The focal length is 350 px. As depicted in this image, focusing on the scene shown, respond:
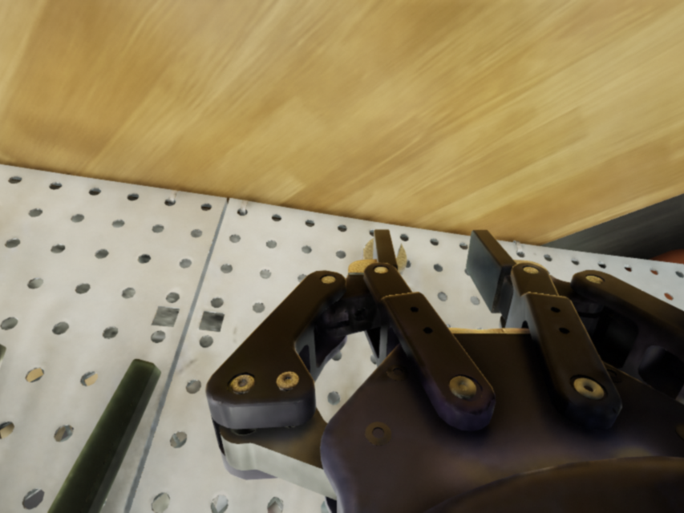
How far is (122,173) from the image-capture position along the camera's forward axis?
25.8cm

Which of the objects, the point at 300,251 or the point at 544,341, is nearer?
the point at 544,341

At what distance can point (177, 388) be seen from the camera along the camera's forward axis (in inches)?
7.34

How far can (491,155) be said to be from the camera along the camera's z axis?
0.769ft

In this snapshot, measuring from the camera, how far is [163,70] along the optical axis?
19.8 centimetres

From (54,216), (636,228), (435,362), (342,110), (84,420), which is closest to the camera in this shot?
(435,362)

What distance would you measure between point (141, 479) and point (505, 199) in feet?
0.918

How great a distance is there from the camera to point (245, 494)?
0.165 meters

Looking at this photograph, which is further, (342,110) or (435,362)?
(342,110)

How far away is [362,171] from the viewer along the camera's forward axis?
0.815 feet

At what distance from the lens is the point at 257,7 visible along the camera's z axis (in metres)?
0.172

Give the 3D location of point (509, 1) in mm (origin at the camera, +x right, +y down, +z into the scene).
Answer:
(80, -122, 166)

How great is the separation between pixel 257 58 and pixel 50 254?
0.564 ft

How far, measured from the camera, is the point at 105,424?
14.5 centimetres

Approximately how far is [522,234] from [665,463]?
0.287 metres

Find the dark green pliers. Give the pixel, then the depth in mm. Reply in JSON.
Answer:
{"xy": [86, 476], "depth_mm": 135}

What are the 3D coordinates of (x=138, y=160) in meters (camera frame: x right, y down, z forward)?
(-0.142, -0.067, 0.248)

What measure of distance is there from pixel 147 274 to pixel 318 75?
15.8cm
